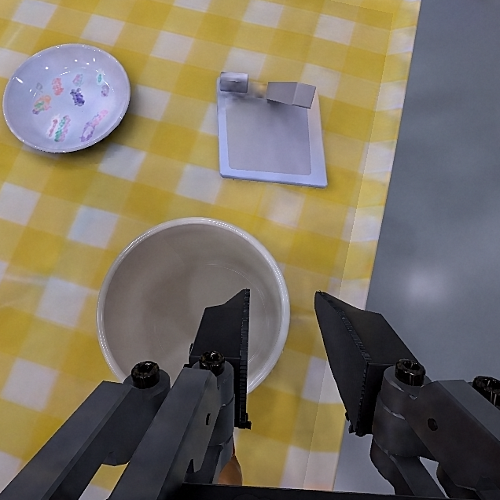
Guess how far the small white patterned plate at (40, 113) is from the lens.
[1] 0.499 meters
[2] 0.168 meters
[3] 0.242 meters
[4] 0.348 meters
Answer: 3
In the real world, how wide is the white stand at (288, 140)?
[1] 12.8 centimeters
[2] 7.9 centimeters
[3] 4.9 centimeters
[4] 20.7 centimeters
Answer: 2
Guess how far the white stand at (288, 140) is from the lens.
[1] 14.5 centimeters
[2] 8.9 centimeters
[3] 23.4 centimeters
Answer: 3
